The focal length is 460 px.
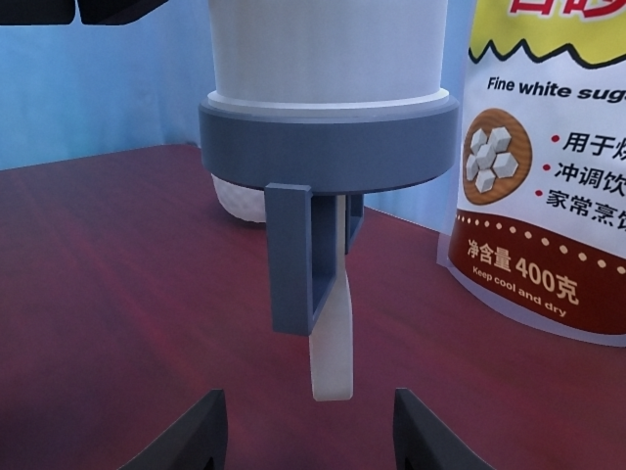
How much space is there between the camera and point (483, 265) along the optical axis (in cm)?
27.1

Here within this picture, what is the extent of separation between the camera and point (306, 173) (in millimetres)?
74

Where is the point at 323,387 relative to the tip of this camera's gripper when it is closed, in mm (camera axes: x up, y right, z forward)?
(8, 3, -7)

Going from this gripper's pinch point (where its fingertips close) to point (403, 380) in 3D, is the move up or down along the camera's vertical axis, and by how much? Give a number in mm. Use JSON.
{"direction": "down", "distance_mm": 26}

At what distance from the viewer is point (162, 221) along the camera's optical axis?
0.415 m

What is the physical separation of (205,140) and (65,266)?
301 millimetres

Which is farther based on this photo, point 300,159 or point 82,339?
point 82,339

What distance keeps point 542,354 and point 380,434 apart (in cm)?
9.9

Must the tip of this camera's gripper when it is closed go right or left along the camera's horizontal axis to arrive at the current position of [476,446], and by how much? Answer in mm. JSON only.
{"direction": "right", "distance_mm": 64}

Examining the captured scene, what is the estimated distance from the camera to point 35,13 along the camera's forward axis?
0.103 meters

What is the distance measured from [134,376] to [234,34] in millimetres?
194

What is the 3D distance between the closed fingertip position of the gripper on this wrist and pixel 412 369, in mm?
124

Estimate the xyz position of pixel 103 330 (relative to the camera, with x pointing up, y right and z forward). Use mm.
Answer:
(-54, -118, 260)

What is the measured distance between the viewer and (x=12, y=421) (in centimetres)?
19.9

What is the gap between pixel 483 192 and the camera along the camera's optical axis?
26.3 centimetres

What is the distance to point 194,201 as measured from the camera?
18.37 inches

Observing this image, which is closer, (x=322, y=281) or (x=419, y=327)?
(x=322, y=281)

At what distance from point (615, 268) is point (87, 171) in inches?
22.49

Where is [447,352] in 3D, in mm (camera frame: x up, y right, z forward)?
(-59, 68, 234)

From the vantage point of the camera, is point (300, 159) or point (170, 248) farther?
point (170, 248)

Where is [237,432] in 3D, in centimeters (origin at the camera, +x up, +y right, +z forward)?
(-8.1, -3.1, 19.0)

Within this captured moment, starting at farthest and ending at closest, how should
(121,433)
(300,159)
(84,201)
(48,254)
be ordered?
(84,201) → (48,254) → (121,433) → (300,159)

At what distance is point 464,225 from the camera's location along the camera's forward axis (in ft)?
0.939

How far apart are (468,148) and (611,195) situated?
82 mm

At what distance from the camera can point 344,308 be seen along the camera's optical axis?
101mm

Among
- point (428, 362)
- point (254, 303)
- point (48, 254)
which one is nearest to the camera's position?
point (428, 362)

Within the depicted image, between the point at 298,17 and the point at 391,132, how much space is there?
22 mm
